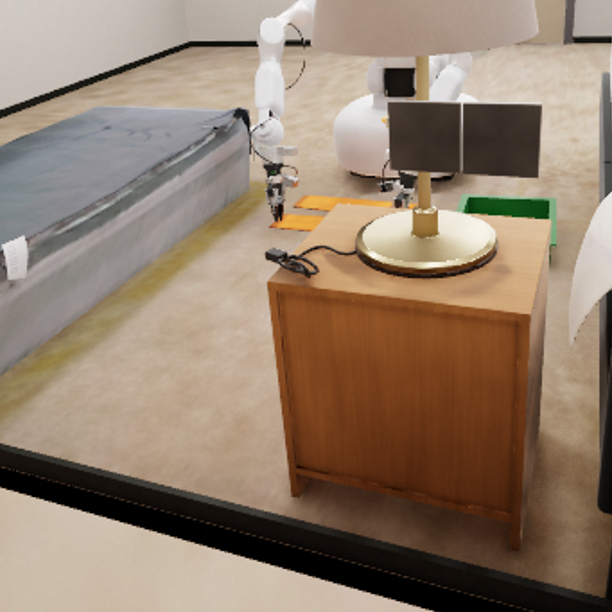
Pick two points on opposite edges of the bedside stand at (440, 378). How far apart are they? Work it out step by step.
Real size ≈ 43.7 cm
Edge pixels: (276, 369), (541, 384)
Size in pixels = √((541 − 276)² + (384 − 369)²) = 265 px
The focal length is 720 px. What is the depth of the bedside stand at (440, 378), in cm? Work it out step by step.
Depth = focal length × real size ÷ size in pixels = 720 × 43.7 ÷ 265 = 118.7 cm
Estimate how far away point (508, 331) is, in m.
1.022
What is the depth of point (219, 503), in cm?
125.3
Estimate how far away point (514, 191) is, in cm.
258.7
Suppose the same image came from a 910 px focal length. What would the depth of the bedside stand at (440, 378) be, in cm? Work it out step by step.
Depth = focal length × real size ÷ size in pixels = 910 × 43.7 ÷ 265 = 150.1 cm
